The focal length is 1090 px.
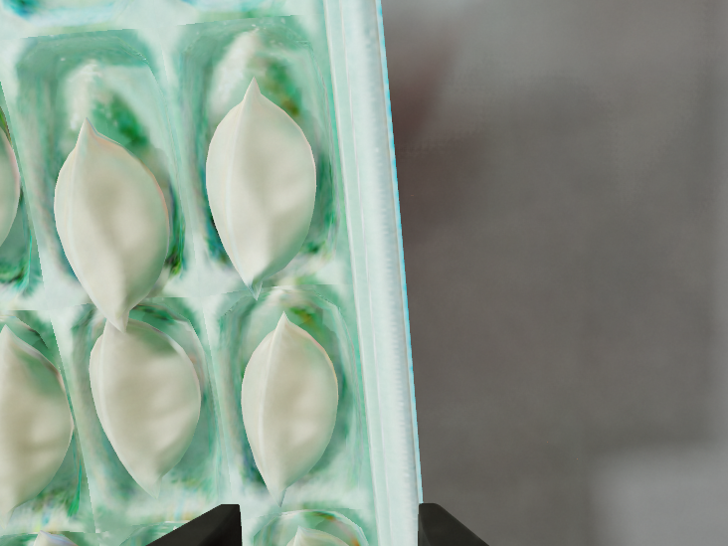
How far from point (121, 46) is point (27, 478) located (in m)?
0.110

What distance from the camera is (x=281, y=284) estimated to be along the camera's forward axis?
0.261 meters

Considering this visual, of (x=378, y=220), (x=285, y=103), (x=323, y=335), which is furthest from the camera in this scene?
(x=323, y=335)

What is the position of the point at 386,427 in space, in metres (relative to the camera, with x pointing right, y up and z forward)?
(0.005, -0.036, 0.254)

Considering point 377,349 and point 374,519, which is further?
point 374,519

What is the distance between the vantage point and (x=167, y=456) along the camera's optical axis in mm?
272

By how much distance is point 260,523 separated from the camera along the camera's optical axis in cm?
28.2

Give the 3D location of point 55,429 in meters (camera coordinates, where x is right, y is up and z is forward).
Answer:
(-0.076, -0.039, 0.271)

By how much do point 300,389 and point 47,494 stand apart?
0.080 meters

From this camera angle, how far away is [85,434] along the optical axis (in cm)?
27.6

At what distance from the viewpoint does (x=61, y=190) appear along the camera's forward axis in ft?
0.800

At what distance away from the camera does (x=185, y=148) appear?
250 mm

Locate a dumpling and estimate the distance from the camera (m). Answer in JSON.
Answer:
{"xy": [138, 400], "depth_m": 0.262}

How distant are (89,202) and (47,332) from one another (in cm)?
3.9

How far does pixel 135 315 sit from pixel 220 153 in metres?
0.056

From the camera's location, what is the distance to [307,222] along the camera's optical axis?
0.831ft

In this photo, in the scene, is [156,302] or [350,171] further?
[156,302]

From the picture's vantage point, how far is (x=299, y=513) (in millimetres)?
294
